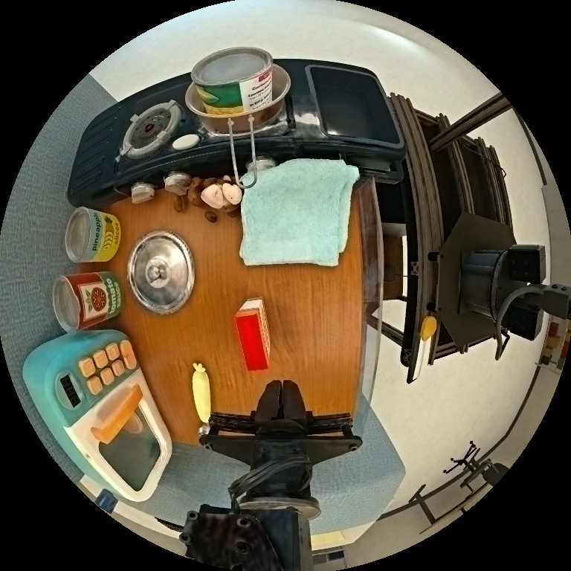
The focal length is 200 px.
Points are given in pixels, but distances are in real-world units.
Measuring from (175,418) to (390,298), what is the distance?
0.842 m

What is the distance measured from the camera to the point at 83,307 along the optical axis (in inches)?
5.16

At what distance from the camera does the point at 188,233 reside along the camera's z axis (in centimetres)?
20.1

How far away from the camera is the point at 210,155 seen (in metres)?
0.154

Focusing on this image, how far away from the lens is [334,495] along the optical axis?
0.622 ft

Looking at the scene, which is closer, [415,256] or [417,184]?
[417,184]

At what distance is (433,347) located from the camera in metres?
0.236

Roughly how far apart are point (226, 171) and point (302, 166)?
84 mm

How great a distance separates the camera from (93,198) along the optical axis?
6.02 inches

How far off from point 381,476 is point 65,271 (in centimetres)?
61.4

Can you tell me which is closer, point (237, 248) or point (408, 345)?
point (237, 248)

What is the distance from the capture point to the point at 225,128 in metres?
0.135

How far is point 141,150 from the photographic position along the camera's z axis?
14.1 centimetres

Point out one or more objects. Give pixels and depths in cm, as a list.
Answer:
- light turquoise cloth (290,213): 18.8 cm
- tomato sauce can (77,302): 12.2 cm
- silver saucepan lid (149,264): 19.8 cm

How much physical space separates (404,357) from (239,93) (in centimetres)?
39.1

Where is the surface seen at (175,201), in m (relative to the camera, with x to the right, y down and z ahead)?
(-0.122, -0.094, 0.185)

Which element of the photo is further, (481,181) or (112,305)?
(481,181)

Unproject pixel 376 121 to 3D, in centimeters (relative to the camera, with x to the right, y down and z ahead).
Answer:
(12.3, -22.1, 18.5)
